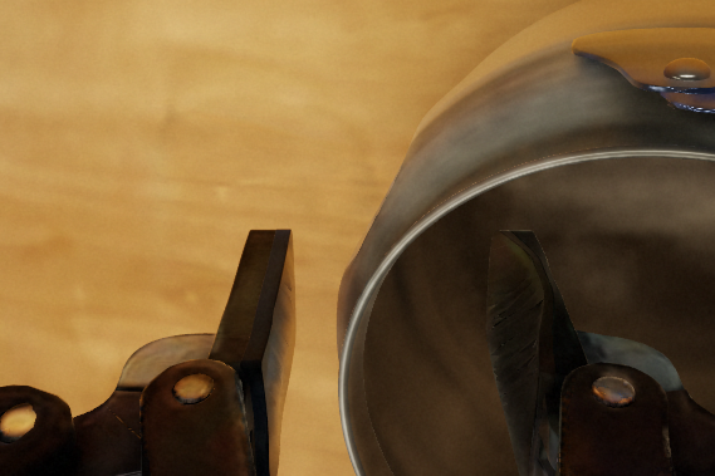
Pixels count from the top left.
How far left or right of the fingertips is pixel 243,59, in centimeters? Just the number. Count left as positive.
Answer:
+3.2
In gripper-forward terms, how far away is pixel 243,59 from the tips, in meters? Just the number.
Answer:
0.074
